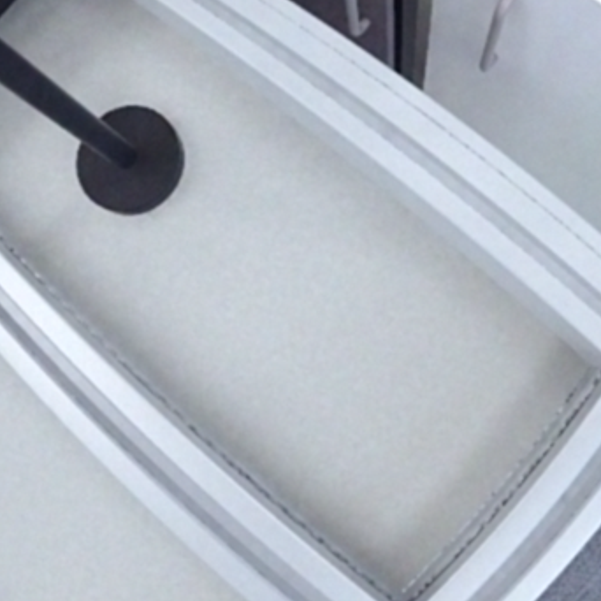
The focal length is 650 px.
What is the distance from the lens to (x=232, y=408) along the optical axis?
0.322 m

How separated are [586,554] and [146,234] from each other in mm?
745

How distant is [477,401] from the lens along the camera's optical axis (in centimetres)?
30.8

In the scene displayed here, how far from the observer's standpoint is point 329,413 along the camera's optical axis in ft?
1.039

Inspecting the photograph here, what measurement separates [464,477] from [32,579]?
0.238m

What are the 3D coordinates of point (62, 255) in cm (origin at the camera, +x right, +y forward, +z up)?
(-13.1, 34.0, 2.3)

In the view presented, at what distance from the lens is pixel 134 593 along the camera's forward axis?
1.051 ft

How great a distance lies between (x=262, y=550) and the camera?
0.942 ft

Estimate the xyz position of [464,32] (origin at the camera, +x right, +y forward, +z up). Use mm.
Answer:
(163, 563, 243)

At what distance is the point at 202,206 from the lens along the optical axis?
33.2 cm

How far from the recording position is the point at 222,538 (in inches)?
11.28

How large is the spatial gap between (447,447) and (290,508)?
7.9 cm

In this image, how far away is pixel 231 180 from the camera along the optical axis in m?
0.332

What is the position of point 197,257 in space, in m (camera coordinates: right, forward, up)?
(-0.053, 0.331, 0.022)

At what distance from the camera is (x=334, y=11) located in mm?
624
